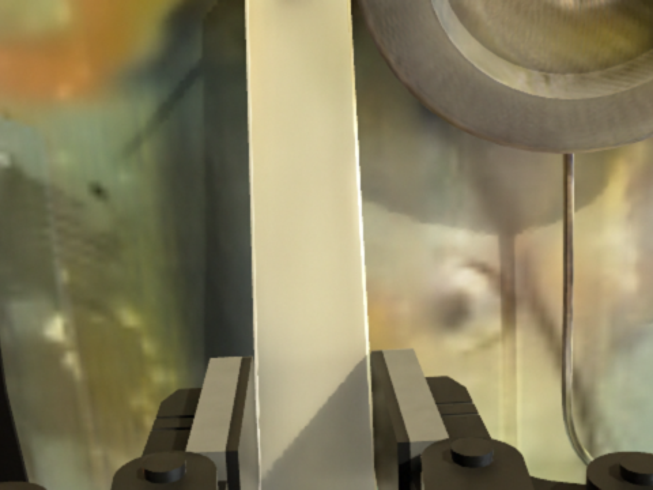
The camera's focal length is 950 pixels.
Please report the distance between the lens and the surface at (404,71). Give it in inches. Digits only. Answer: 9.3
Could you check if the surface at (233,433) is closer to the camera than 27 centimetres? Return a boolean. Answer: true
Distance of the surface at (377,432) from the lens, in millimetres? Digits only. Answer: 149
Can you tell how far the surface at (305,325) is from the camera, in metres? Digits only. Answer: 0.152
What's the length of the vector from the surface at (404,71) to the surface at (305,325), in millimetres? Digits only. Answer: 102
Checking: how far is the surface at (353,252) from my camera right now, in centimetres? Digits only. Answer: 14.9
